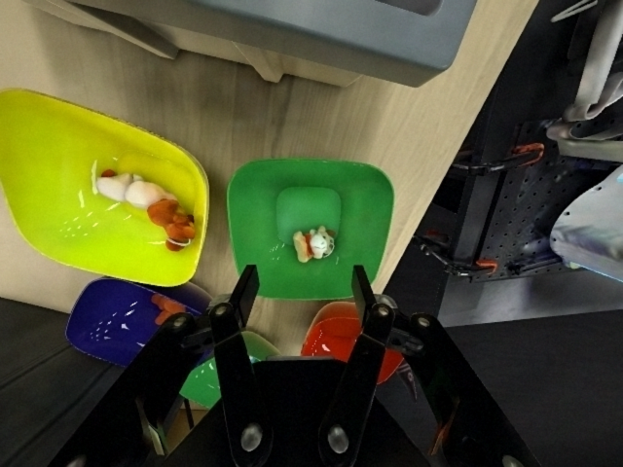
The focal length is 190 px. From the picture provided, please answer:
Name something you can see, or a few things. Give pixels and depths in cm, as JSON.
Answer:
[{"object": "rust plush animal", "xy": [181, 226], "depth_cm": 25.7}, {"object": "white plush animal", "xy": [149, 196], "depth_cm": 25.0}, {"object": "headset", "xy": [589, 32], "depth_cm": 21.8}]

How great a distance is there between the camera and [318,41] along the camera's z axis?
0.096m

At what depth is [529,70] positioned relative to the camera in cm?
26.3

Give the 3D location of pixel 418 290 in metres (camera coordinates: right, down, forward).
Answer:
(0.895, 0.478, 1.596)

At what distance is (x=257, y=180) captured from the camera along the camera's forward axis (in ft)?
0.803

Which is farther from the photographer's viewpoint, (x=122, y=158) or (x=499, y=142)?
(x=499, y=142)

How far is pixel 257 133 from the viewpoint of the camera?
0.849ft

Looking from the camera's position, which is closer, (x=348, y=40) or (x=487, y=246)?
(x=348, y=40)

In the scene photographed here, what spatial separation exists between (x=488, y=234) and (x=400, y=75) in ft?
1.275

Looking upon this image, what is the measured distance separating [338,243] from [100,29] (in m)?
0.382

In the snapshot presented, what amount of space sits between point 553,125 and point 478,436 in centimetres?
41.2

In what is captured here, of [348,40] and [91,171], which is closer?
[348,40]

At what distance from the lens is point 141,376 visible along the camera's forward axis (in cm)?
7.4

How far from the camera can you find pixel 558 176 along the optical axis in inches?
12.55

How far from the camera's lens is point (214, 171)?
0.277m

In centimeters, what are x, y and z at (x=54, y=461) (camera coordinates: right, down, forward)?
(-7.4, 6.5, 5.4)

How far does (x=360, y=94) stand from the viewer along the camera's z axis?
245mm

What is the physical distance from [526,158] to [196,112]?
18.46 inches
